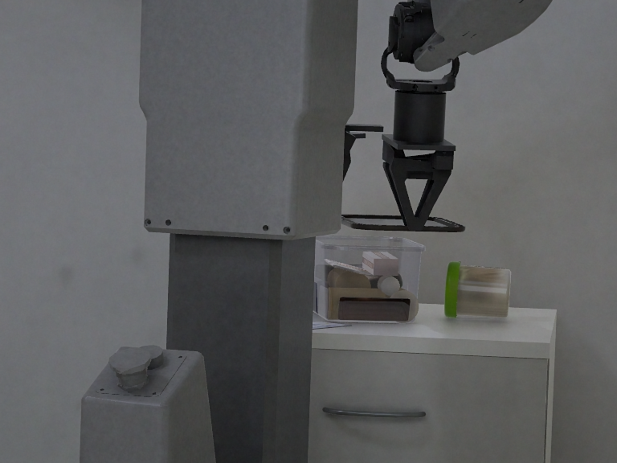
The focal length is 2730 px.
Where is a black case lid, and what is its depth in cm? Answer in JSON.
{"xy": [388, 224], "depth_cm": 312.5}
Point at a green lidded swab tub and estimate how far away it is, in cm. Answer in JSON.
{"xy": [488, 297], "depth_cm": 334.2}
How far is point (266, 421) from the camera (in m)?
2.767
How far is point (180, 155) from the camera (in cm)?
276.0
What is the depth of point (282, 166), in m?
2.729
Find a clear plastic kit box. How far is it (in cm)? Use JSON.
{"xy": [349, 273], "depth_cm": 324.4}
